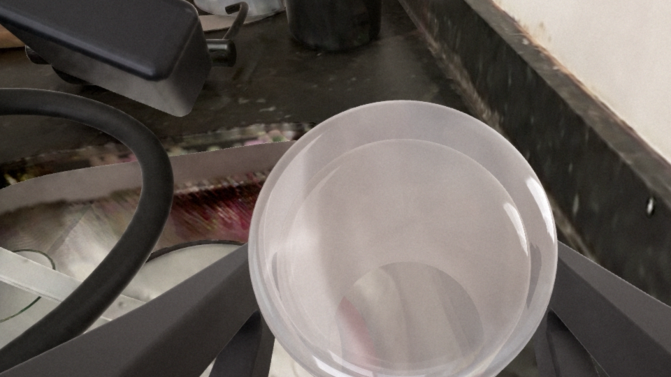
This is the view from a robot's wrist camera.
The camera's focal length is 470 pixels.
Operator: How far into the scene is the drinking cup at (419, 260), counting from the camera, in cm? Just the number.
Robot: 6.8
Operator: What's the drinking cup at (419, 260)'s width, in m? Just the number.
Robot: 0.046
